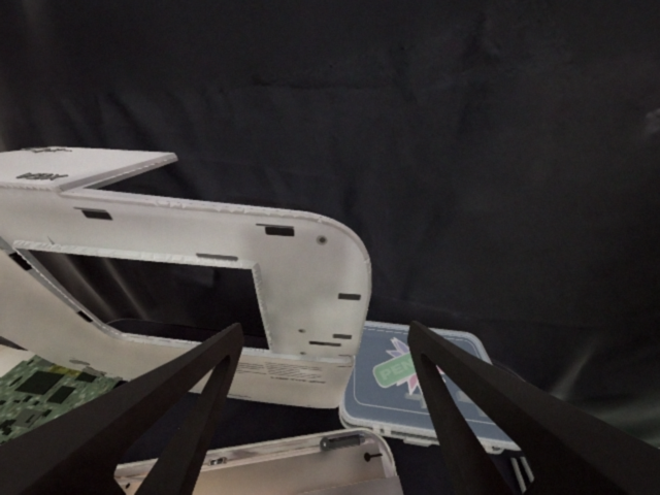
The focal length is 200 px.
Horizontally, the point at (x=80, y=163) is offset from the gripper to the left.
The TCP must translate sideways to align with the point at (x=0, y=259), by seventeen centimetres left.
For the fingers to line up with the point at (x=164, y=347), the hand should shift twelve centimetres left.
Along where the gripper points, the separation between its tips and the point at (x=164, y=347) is three centimetres.
